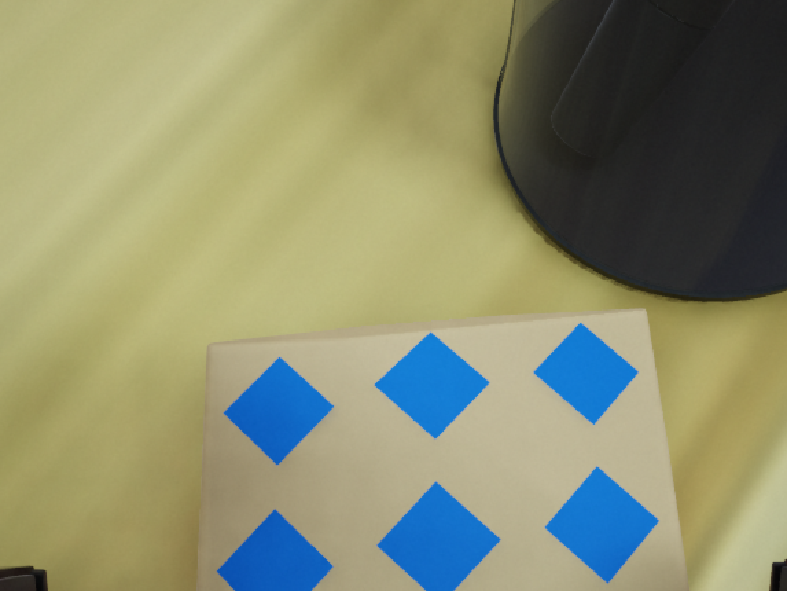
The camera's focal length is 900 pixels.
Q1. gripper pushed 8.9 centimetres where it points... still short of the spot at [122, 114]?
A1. Yes.

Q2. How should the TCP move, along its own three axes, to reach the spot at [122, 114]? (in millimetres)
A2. 65 millimetres left, 43 millimetres up, 116 millimetres forward.

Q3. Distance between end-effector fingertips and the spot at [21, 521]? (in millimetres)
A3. 96 millimetres.

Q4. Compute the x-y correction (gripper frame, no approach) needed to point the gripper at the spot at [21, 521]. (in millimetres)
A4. 71 millimetres left, 24 millimetres down.

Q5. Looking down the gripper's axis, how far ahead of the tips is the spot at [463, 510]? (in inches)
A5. 0.3 inches.

